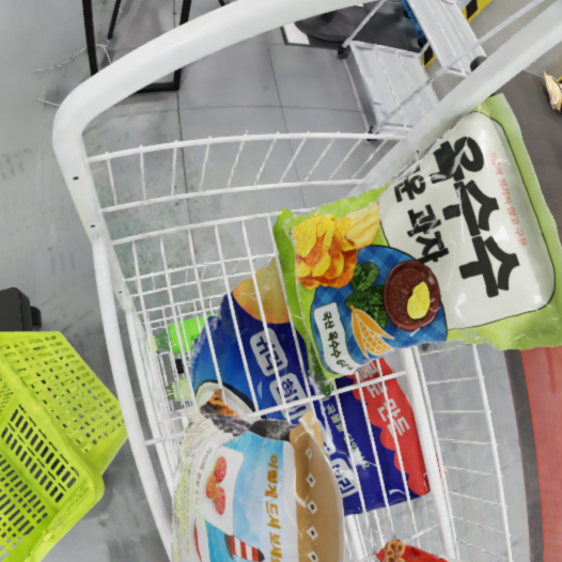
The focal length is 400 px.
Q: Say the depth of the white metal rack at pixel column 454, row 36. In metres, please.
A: It's about 1.289 m away.
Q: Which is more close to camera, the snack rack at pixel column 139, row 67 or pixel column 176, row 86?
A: the snack rack at pixel column 139, row 67
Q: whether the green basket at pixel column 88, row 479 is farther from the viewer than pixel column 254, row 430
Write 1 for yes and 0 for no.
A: 1
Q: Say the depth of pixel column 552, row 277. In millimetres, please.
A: 205 mm from the camera.
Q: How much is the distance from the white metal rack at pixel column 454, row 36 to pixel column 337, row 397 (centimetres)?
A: It's about 155.2 cm.
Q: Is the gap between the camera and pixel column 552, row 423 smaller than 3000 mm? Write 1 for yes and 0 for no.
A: 1
